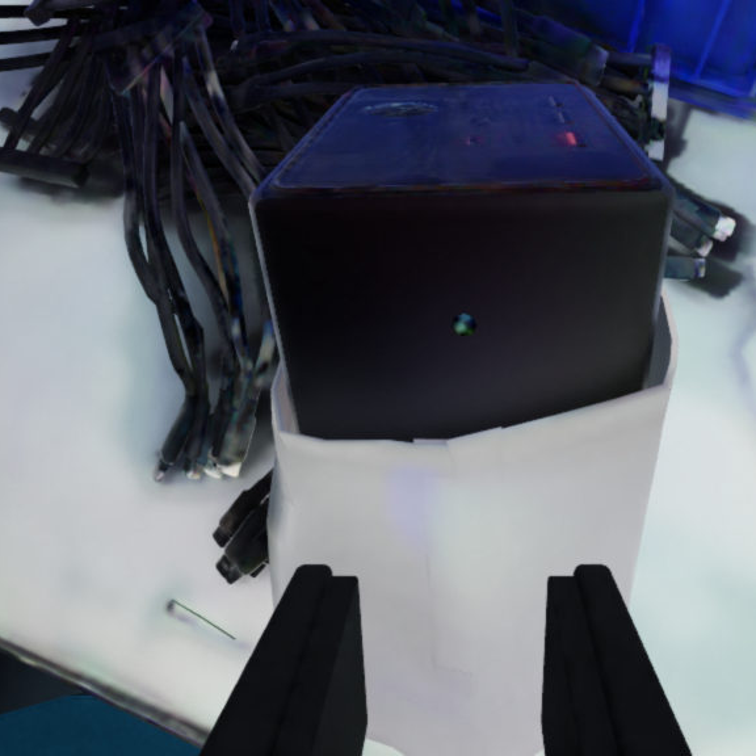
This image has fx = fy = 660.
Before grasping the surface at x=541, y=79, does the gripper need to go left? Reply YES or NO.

NO.

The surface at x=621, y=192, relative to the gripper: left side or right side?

Right.

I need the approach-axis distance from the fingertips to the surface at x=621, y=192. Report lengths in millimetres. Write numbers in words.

Forty-one millimetres.

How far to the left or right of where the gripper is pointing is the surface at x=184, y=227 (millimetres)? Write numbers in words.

One hundred ten millimetres left.

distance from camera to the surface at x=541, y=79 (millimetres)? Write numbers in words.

Two hundred eighty-one millimetres.

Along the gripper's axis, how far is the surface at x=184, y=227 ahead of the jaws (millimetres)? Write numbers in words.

One hundred ninety-eight millimetres.

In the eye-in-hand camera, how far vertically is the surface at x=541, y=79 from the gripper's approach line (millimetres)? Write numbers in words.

Eighty-five millimetres up.

